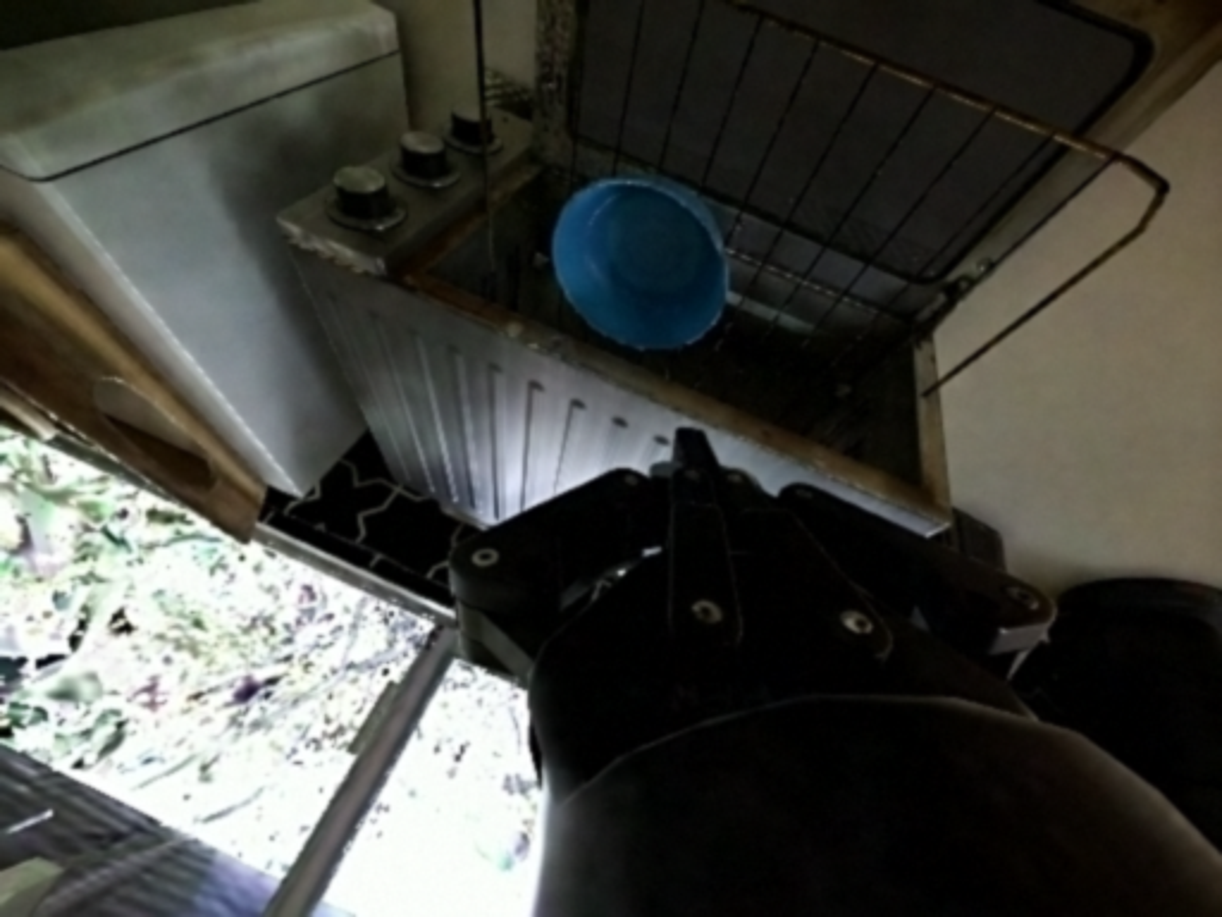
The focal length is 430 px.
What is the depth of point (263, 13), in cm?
28.1
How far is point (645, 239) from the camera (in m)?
0.290
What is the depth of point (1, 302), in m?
0.239
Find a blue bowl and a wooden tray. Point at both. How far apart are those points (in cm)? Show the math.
Blue bowl: pixel (636, 232), depth ≈ 28.8 cm
Wooden tray: pixel (72, 347), depth ≈ 27.7 cm
Difference across the image ≈ 37.2 cm
Depth difference = 28.8 - 27.7 = 1.1 cm
Total distance = √(difference across the image² + depth difference²) = √(37.2² + 1.1²) = 37.2 cm
